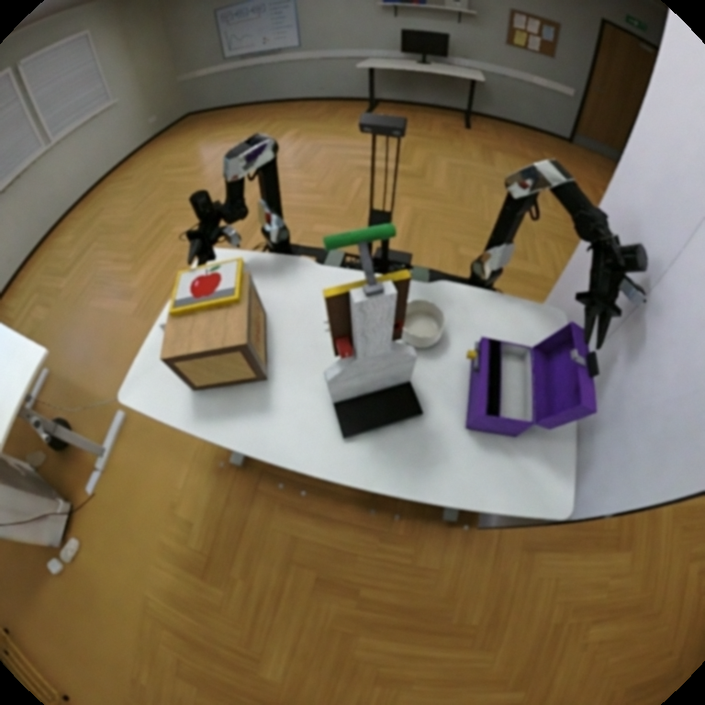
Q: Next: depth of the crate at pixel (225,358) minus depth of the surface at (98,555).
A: Around -16.4 in
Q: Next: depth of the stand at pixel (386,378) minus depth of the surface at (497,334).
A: Around -4.8 in
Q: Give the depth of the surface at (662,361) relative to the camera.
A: Around 15.0 in
